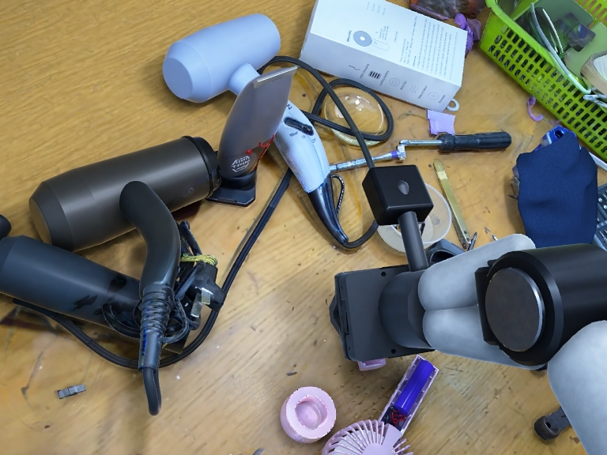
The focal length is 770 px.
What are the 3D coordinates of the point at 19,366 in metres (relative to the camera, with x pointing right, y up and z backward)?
(-0.217, -0.106, -0.589)

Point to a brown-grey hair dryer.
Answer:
[67,225]

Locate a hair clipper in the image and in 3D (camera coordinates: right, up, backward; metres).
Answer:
[239, 131], at (-0.052, 0.079, -0.631)

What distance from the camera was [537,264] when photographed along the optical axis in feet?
1.34

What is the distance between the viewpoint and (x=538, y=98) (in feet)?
2.87

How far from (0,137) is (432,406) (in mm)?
444

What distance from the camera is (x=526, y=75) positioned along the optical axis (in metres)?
0.86

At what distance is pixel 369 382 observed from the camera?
665 mm

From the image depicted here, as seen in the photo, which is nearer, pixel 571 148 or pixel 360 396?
pixel 360 396

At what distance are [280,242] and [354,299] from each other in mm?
157

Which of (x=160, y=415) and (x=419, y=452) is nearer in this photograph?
(x=160, y=415)

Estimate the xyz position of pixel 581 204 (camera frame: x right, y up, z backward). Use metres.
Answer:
(0.274, 0.022, -0.760)

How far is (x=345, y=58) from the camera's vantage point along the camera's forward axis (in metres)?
0.79

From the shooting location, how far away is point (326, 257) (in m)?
0.71

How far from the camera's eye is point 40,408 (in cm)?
57.9

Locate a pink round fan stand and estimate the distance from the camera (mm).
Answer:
(304, 415), 631 mm

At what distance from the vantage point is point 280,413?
2.057ft

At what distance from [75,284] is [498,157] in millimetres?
467

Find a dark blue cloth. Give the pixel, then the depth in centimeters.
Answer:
(570, 177), 75.9 centimeters

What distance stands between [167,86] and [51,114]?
113mm

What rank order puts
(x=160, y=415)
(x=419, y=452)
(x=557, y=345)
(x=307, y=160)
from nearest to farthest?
1. (x=557, y=345)
2. (x=160, y=415)
3. (x=419, y=452)
4. (x=307, y=160)

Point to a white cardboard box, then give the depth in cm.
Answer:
[367, 50], 77.5 cm

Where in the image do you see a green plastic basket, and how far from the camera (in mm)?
[554,103], 882 mm
